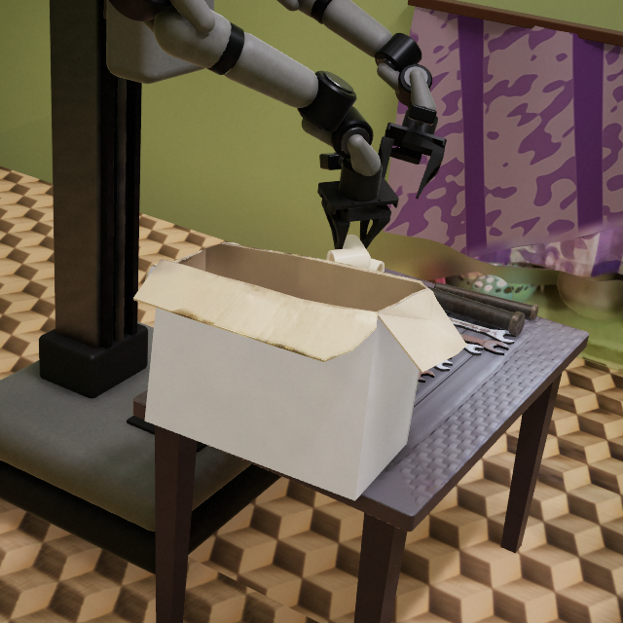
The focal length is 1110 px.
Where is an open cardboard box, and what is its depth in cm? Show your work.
Location: (291, 395)
Edge pixels: (135, 295), (414, 401)
Span in the image = sqrt((414 - 135)^2 + (401 - 295)^2) = 298 px
Actual span: about 37.2 cm
Distance = focal length * actual span / span in the image = 1110 * 37.2 / 298 = 138.6 cm
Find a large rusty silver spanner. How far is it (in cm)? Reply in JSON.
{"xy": [490, 332], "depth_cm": 177.1}
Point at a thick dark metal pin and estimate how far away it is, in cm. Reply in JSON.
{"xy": [458, 309], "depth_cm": 181.0}
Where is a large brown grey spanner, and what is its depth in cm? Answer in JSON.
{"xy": [486, 344], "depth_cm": 173.1}
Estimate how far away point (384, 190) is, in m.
1.590
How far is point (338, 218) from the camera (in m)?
1.572
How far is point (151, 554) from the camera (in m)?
1.739
